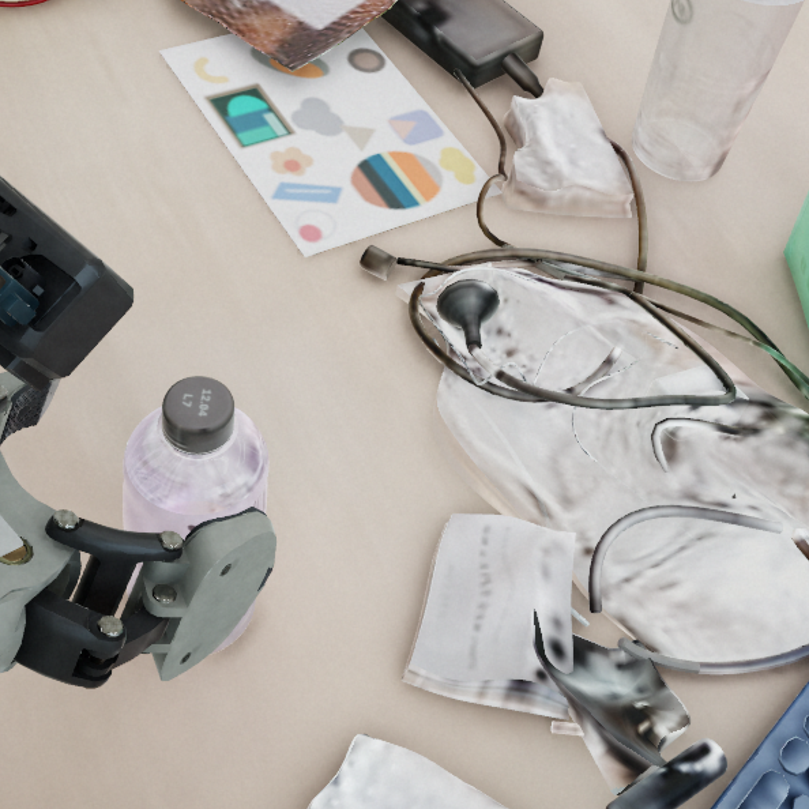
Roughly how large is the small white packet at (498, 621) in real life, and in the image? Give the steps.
Actual size ~ 10.0 cm
Edge pixels: (484, 705), (517, 519)
Size in pixels = sqrt((517 - 484)**2 + (705 - 519)**2) = 189 px
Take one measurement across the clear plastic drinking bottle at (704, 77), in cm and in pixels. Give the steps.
Actual size ~ 7.7 cm
Edge pixels: (652, 59), (757, 96)
Size in pixels = sqrt((757 - 652)**2 + (96 - 59)**2) = 111 px
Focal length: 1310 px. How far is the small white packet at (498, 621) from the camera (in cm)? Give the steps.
Depth = focal length * actual size / size in pixels = 1310 * 10.0 / 189 = 69.3 cm
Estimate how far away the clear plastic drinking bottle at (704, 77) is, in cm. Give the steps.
Depth = focal length * actual size / size in pixels = 1310 * 7.7 / 111 = 90.9 cm
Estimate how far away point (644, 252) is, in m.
0.874
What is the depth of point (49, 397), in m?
0.489
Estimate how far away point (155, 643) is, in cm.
41.5
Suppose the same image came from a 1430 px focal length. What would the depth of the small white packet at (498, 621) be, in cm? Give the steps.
Depth = focal length * actual size / size in pixels = 1430 * 10.0 / 189 = 75.7 cm
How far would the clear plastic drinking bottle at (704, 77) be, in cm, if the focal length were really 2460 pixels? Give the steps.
Depth = focal length * actual size / size in pixels = 2460 * 7.7 / 111 = 170.6 cm
